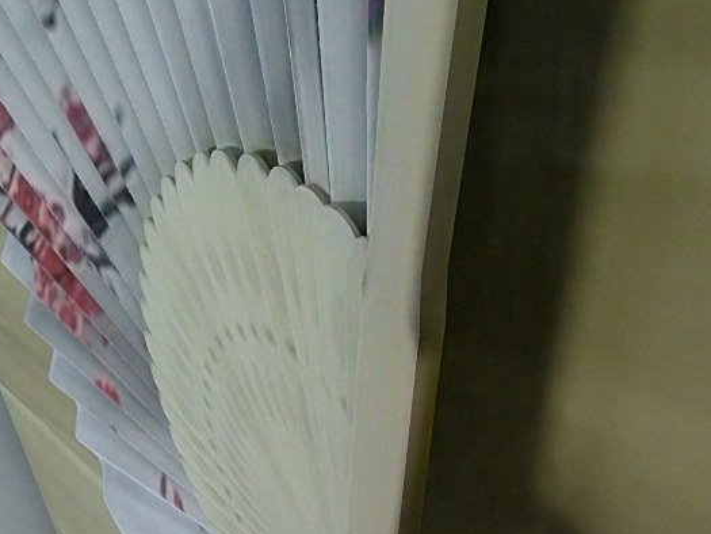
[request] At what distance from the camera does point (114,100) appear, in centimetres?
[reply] ~16.8 centimetres.
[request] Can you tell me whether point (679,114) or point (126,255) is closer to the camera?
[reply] Point (679,114).
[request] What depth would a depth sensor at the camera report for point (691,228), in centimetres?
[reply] ~8.8 centimetres.
